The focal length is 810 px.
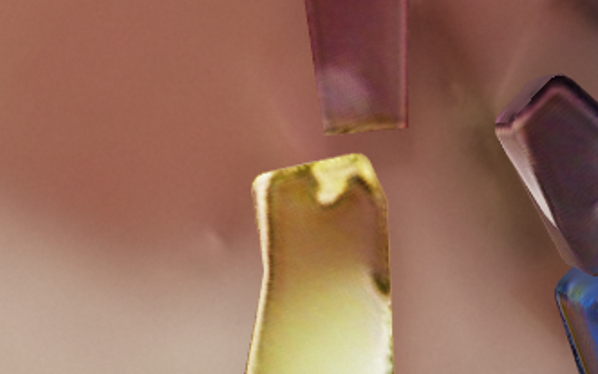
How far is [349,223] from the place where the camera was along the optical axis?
0.189 meters

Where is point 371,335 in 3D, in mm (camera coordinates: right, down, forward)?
(17, 35, 191)

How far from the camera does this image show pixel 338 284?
0.190 metres

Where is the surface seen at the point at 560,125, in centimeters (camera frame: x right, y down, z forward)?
(5.8, -1.3, 17.7)

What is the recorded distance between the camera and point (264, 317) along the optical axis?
0.191 m

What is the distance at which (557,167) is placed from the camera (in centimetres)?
17.8

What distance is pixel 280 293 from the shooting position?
190mm

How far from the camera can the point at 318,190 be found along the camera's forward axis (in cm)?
18.8

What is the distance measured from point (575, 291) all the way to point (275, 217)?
73mm

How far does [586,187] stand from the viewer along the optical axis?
0.584 feet

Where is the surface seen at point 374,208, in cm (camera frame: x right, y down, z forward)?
(1.8, 0.5, 18.9)

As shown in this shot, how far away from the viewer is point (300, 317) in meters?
0.191

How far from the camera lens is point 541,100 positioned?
0.177 meters
